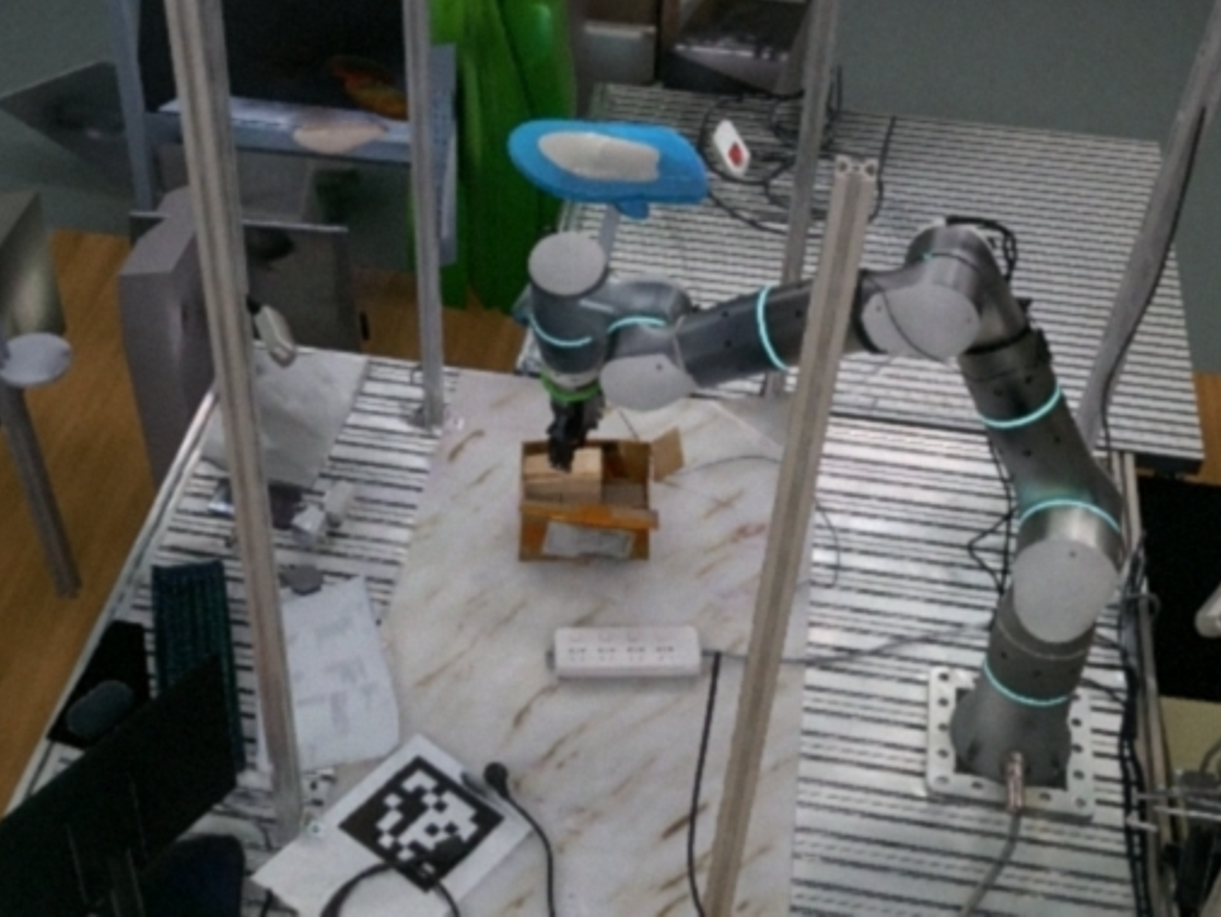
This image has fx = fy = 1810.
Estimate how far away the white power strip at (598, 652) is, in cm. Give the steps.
Physical size ≈ 21.9 cm
Edge pixels: (545, 652), (699, 652)
Size in the image = 699 − 545 = 154 px
Distance = focal length × physical size ÷ size in the image = 1810 × 21.9 ÷ 154 = 257.4 cm
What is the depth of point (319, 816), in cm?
236.1
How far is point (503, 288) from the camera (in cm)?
427.0
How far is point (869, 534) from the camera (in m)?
2.78
